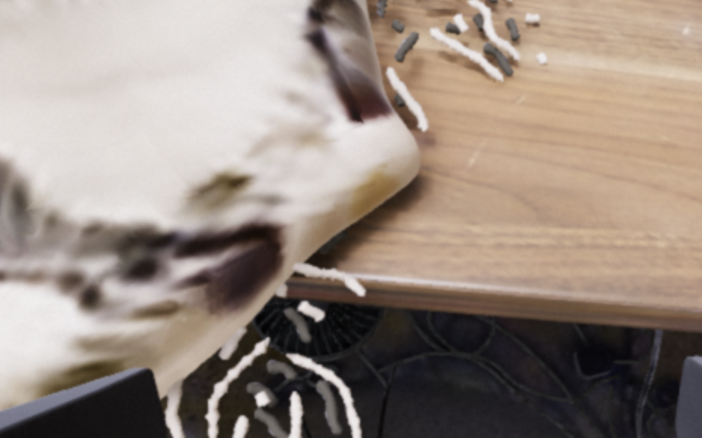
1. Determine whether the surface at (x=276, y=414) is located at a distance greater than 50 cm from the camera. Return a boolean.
True
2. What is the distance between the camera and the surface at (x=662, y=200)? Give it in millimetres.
~288 mm.
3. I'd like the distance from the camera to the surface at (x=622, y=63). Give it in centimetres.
~32.1 cm.
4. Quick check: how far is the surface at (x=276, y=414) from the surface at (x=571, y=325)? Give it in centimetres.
~48.7 cm.
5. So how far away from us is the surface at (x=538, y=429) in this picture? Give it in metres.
~1.092 m.
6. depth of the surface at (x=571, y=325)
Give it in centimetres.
~117.0 cm.
